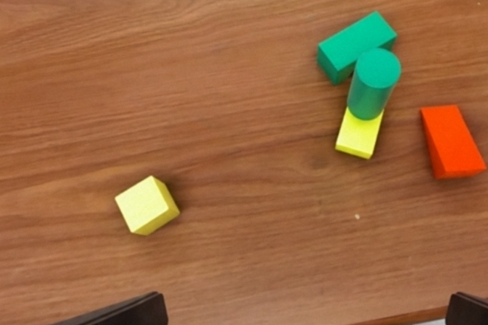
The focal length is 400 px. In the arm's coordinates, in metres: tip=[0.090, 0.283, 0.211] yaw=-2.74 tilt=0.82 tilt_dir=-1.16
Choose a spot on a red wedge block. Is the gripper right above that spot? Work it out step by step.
Red wedge block: at (458, 144)
Going straight down, the gripper lands at: (303, 278)
Error right in the picture ≈ 0.120 m
Error up in the picture ≈ 0.096 m
Picture right, in the arm's axes = (cos(yaw), sin(yaw)) = (cos(-2.74), sin(-2.74)) = (-0.920, -0.391)
Picture up, in the arm's axes = (-sin(yaw), cos(yaw)) = (0.391, -0.920)
Move = error right · picture right + error up · picture up = 0.120 · (-0.920, -0.391) + 0.096 · (0.391, -0.920) = (-0.073, -0.135) m
Target = tip + move = (0.090, 0.283) + (-0.073, -0.135) = (0.017, 0.148) m
Length of the move = √((-0.073)² + (-0.135)²) = 0.153 m
Lined up (within 0.02 m)? 0.153 ≥ 0.02, so no
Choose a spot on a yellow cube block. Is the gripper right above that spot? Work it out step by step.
Yellow cube block: at (137, 207)
Going straight down, the gripper lands at: (303, 278)
Error right in the picture ≈ -0.116 m
Error up in the picture ≈ 0.048 m
Picture right, in the arm's axes = (cos(yaw), sin(yaw)) = (cos(-2.74), sin(-2.74)) = (-0.920, -0.391)
Picture up, in the arm's axes = (-sin(yaw), cos(yaw)) = (0.391, -0.920)
Move = error right · picture right + error up · picture up = -0.116 · (-0.920, -0.391) + 0.048 · (0.391, -0.920) = (0.125, 0.001) m
Target = tip + move = (0.090, 0.283) + (0.125, 0.001) = (0.215, 0.284) m
Length of the move = √(0.125² + 0.001²) = 0.125 m
Lined up (within 0.02 m)? 0.125 ≥ 0.02, so no
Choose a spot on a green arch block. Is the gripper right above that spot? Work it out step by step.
Green arch block: at (350, 46)
Going straight down, the gripper lands at: (303, 278)
Error right in the picture ≈ 0.040 m
Error up in the picture ≈ 0.175 m
Picture right, in the arm's axes = (cos(yaw), sin(yaw)) = (cos(-2.74), sin(-2.74)) = (-0.920, -0.391)
Picture up, in the arm's axes = (-sin(yaw), cos(yaw)) = (0.391, -0.920)
Move = error right · picture right + error up · picture up = 0.040 · (-0.920, -0.391) + 0.175 · (0.391, -0.920) = (0.032, -0.177) m
Target = tip + move = (0.090, 0.283) + (0.032, -0.177) = (0.122, 0.106) m
Length of the move = √(0.032² + (-0.177)²) = 0.180 m
Lined up (within 0.02 m)? 0.180 ≥ 0.02, so no
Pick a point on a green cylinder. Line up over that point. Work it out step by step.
Green cylinder: at (385, 75)
Going straight down, the gripper lands at: (303, 278)
Error right in the picture ≈ 0.054 m
Error up in the picture ≈ 0.126 m
Picture right, in the arm's axes = (cos(yaw), sin(yaw)) = (cos(-2.74), sin(-2.74)) = (-0.920, -0.391)
Picture up, in the arm's axes = (-sin(yaw), cos(yaw)) = (0.391, -0.920)
Move = error right · picture right + error up · picture up = 0.054 · (-0.920, -0.391) + 0.126 · (0.391, -0.920) = (0.000, -0.137) m
Target = tip + move = (0.090, 0.283) + (0.000, -0.137) = (0.090, 0.146) m
Length of the move = √(0.000² + (-0.137)²) = 0.137 m
Lined up before moving (within 0.02 m)? 0.137 ≥ 0.02, so no
